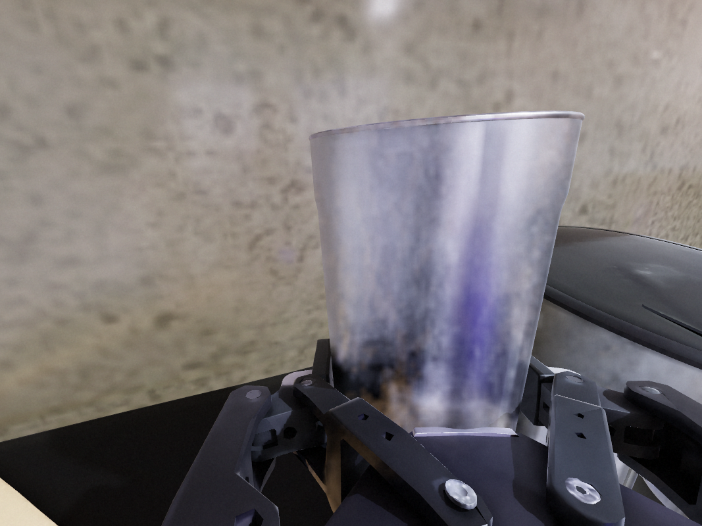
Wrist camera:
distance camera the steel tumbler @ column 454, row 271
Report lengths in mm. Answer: 79 mm
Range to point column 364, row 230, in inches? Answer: 3.3 in
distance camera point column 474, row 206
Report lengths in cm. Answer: 7.3 cm
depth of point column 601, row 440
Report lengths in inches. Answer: 3.0 in
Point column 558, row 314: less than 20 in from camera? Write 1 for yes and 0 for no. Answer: 1
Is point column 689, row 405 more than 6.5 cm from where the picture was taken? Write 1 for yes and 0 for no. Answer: 1
